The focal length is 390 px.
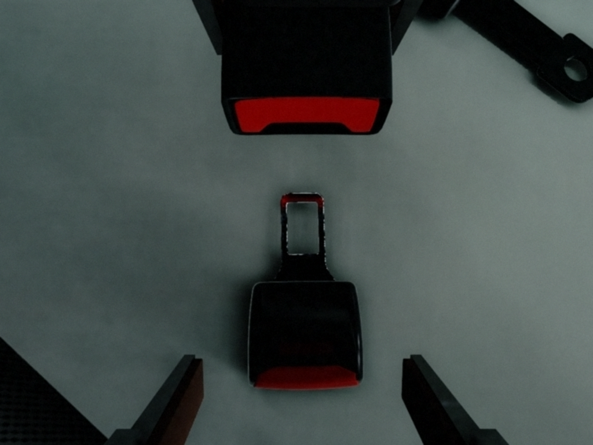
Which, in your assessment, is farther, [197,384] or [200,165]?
[200,165]

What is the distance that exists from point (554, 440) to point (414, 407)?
0.356ft

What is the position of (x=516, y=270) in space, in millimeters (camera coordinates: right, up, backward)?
(108, -23, -191)

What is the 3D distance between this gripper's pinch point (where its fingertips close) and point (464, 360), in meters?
0.091

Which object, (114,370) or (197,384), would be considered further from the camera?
(114,370)

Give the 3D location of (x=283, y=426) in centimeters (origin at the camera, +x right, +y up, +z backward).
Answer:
(-0.6, -9.5, -18.1)

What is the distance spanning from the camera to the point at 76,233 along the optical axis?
19.3cm

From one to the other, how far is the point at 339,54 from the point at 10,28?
20.1cm

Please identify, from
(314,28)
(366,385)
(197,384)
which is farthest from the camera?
(366,385)

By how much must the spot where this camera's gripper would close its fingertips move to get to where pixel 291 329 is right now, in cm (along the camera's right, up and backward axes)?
(-0.4, 1.2, -2.0)

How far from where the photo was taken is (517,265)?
0.628ft

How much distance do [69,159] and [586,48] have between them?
27.0cm

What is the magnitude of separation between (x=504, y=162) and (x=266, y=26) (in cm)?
14.7

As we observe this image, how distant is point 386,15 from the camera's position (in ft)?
0.362

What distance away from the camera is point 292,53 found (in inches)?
4.23

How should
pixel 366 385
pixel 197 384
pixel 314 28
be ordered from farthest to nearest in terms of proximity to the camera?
1. pixel 366 385
2. pixel 197 384
3. pixel 314 28

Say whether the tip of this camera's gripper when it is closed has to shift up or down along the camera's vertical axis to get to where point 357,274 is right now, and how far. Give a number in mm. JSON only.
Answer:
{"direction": "up", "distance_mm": 29}

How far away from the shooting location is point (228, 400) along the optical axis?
18.2 centimetres

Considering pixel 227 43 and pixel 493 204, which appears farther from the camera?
pixel 493 204

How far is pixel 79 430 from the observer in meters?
0.207

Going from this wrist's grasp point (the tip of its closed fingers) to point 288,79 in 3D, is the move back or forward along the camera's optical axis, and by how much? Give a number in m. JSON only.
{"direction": "back", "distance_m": 0.032}

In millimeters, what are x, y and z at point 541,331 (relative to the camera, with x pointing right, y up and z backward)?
(118, -52, -187)

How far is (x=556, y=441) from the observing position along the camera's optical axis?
180 millimetres

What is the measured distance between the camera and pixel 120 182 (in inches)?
7.72

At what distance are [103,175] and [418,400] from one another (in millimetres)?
174

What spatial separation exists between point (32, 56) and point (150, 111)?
0.071m
